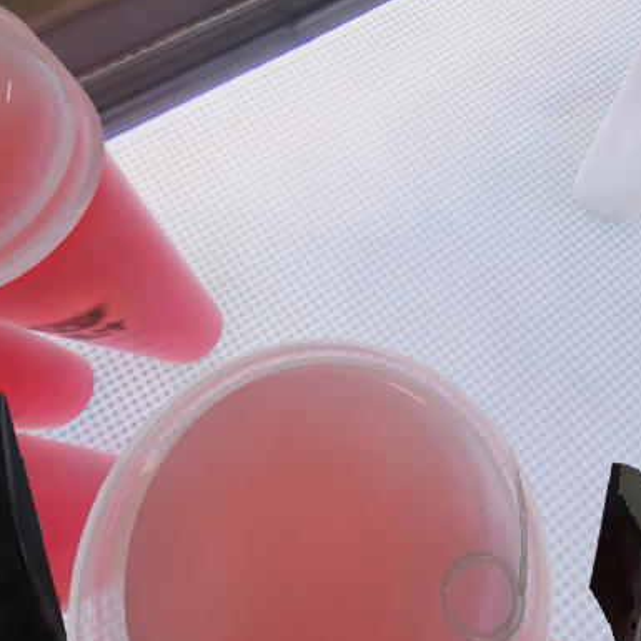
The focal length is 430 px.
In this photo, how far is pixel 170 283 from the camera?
0.703 feet

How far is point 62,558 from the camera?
0.485 feet

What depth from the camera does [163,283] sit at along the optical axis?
0.208 meters

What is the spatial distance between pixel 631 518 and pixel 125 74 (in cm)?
39.9

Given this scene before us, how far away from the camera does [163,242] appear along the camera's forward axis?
206mm

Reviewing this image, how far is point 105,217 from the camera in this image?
0.157 meters

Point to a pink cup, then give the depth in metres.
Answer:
[263, 558], 0.076 metres

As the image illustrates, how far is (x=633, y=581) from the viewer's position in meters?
0.056

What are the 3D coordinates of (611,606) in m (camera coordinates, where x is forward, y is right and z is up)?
(0.062, 0.050, -0.048)

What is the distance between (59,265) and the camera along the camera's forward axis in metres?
0.149

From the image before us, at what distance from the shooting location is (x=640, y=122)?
8.25 inches

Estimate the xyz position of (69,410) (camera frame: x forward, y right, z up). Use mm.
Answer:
(289, -144, -56)
